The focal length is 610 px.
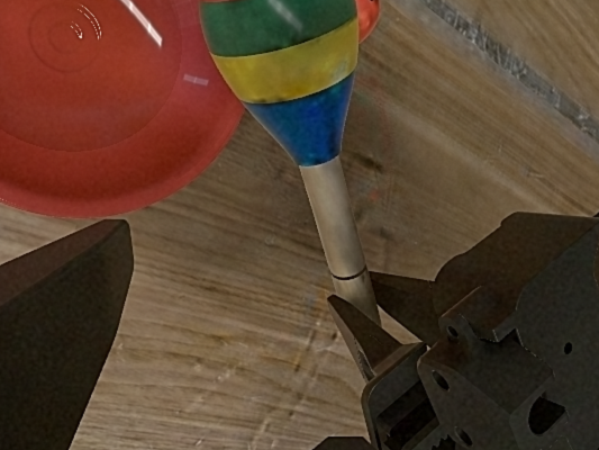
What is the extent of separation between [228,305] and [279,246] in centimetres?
5.1

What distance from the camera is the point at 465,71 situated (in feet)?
1.53

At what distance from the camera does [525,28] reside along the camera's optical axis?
49.5 cm

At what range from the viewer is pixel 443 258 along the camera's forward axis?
498 mm

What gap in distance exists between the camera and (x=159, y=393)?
0.38 m

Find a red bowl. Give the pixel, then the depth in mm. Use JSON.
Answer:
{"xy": [11, 74], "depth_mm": 290}

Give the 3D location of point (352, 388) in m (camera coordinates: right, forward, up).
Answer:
(0.041, 0.472, -0.126)

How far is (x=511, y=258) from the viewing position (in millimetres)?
162

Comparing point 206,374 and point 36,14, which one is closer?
point 36,14

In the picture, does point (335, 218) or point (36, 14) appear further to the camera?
point (36, 14)

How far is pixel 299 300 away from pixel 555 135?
0.30 meters

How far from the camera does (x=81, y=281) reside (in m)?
0.09

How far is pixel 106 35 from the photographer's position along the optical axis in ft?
1.02

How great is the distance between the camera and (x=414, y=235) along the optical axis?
1.555ft

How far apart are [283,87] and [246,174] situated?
184 millimetres

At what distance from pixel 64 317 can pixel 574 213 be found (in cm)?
58.9

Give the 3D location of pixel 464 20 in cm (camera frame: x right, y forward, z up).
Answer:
(12.7, 45.5, 15.6)
